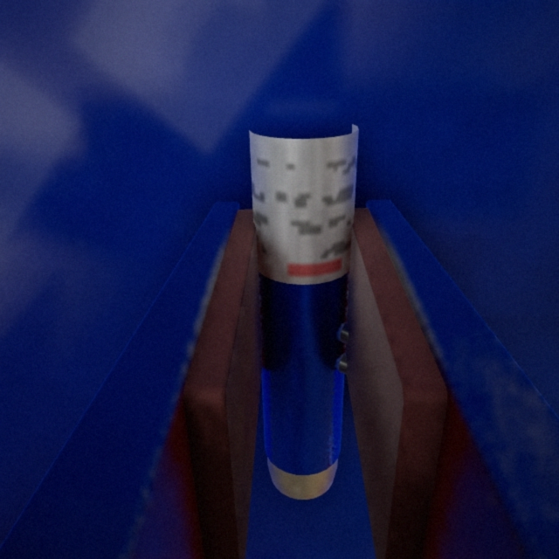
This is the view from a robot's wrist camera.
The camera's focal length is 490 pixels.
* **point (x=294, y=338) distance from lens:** 2.7 inches
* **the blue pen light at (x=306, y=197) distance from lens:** 2.3 inches
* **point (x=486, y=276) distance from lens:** 3.5 inches
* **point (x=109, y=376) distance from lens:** 1.4 inches
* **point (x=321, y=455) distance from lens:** 3.1 inches
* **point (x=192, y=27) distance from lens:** 2.8 inches
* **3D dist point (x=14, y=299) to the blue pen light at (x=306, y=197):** 2.5 inches
